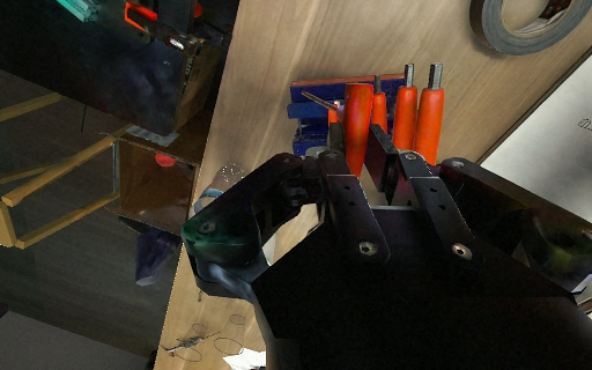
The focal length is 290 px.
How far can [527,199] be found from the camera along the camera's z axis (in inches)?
4.02

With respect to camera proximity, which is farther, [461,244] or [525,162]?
[525,162]

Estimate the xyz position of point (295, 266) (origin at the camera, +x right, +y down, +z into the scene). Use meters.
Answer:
(0.000, 0.023, 0.081)

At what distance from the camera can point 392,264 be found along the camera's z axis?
0.264 feet

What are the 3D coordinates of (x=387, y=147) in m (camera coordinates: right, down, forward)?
(0.044, -0.018, 0.139)

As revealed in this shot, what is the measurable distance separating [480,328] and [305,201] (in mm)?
92

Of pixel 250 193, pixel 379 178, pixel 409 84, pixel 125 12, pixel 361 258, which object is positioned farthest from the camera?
pixel 125 12

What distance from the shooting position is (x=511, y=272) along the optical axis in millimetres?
80

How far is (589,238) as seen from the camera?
0.086 metres

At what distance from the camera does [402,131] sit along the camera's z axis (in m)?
0.313

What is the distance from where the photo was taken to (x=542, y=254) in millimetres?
87

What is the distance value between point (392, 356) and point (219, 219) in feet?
0.209

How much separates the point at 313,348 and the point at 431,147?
28.6 centimetres

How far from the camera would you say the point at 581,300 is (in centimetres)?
31.7

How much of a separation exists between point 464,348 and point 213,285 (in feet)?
0.247

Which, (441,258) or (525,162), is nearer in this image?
(441,258)

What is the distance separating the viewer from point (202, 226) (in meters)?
0.088
